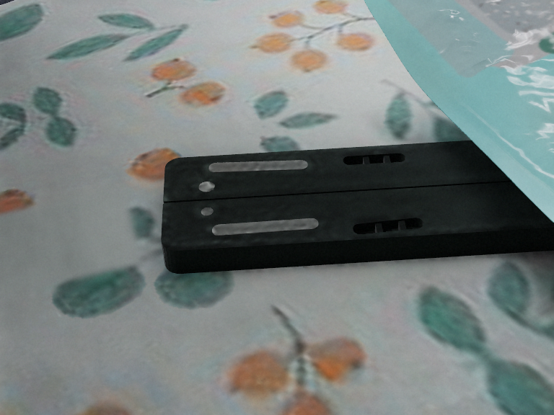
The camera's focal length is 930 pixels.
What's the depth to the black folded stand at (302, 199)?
15.5 inches

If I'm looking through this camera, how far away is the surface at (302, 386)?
13.2 inches

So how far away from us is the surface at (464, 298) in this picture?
14.4 inches

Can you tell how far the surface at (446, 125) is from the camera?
17.8 inches

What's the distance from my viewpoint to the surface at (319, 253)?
14.9 inches

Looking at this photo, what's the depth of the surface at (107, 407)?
13.1 inches

